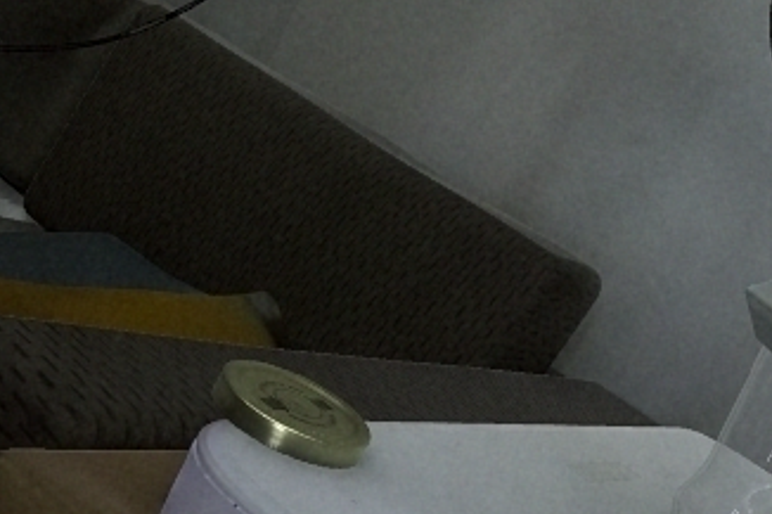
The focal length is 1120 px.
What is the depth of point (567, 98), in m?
1.233
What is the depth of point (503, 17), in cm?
128.4
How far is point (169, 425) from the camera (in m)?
0.554
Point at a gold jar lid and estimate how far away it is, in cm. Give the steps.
Position in the image: (252, 406)
Endpoints: (217, 377), (364, 451)
Size in pixels = sqrt((364 - 217)^2 + (451 - 377)^2) = 165 px
Actual size ≈ 6.4 cm
Depth = focal length * actual size / size in pixels = 1120 * 6.4 / 165 = 43.4 cm
